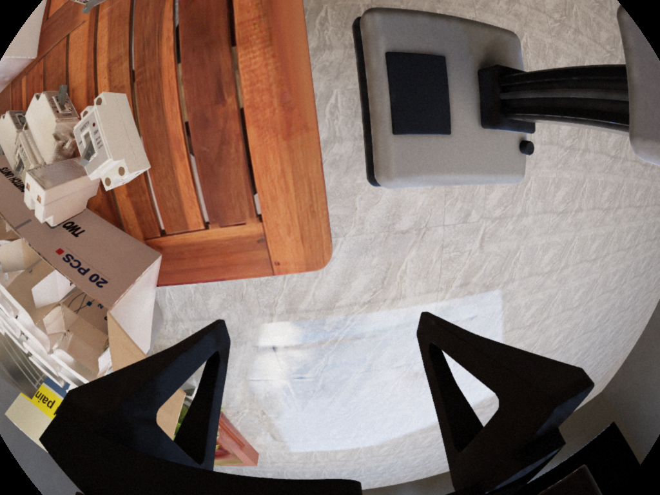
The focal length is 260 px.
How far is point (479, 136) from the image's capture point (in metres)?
0.546

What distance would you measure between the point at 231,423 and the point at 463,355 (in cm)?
184.6

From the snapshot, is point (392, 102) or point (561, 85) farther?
point (392, 102)

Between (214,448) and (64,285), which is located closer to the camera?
(214,448)

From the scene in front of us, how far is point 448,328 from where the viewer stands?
3.37 inches

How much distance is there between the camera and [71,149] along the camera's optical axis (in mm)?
163

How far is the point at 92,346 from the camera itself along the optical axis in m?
0.164

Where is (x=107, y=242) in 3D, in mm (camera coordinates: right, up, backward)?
(-212, 5, -185)

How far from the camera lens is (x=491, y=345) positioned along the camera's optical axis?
6.6cm

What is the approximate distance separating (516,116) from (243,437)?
2207mm

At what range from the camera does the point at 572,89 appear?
232 mm

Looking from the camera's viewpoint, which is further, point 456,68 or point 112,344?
point 456,68

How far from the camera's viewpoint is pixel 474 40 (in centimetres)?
43.5

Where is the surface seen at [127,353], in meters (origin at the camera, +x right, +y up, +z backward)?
(-0.158, -0.083, -0.149)

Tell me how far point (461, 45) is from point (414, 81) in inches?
7.16

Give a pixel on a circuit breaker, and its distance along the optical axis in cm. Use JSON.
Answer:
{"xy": [46, 193], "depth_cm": 11.4}

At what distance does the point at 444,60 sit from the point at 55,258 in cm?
74.2

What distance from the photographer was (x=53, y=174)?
0.413ft

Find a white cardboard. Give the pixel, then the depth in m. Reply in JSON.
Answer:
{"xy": [53, 286], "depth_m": 0.130}
